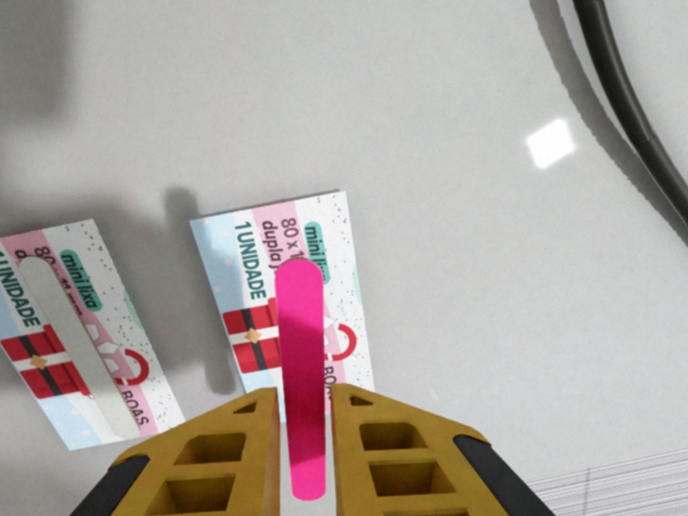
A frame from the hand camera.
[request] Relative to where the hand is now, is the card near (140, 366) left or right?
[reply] Hmm, left.
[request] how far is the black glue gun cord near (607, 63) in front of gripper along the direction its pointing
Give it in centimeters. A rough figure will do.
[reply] Approx. 4 centimeters.
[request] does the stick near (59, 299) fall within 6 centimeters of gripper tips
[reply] no
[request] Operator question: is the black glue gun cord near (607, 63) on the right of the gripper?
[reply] yes
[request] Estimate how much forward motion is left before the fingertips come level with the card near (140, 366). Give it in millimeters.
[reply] Looks like 40 millimeters.
